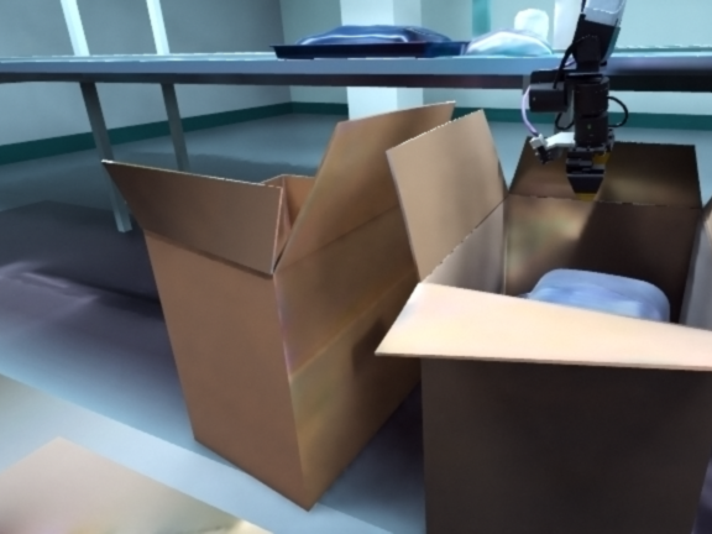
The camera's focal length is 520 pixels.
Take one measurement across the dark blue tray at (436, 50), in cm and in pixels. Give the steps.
Actual size ≈ 46.9 cm
Opposite edges: (275, 52), (464, 48)
Apparent size = √((464 − 275)² + (52 − 48)²) = 189 px
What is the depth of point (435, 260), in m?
0.755
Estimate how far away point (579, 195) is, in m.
0.910
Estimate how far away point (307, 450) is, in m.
0.909
